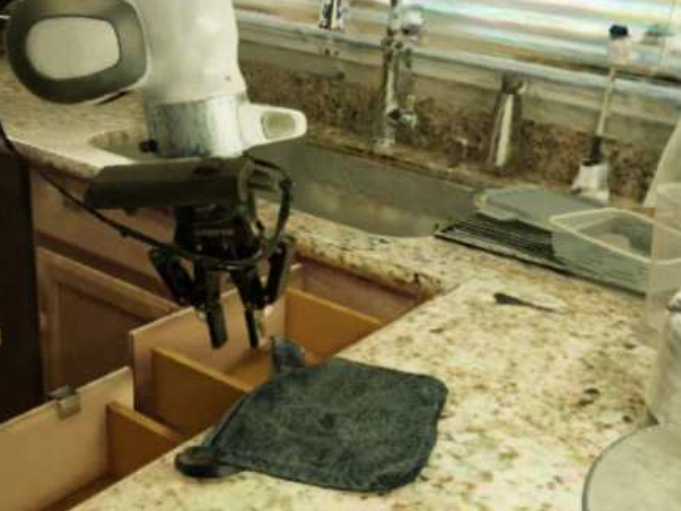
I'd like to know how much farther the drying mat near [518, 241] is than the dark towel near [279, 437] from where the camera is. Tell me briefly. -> Just about 0.52 m.
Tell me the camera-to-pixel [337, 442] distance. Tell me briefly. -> It's roughly 0.74 m from the lens.
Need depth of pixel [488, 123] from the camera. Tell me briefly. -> I'd estimate 1.70 m.
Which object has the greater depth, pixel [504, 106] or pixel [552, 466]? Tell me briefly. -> Pixel [504, 106], it's more distant.
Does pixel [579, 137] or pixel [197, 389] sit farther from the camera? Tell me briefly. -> I think pixel [579, 137].
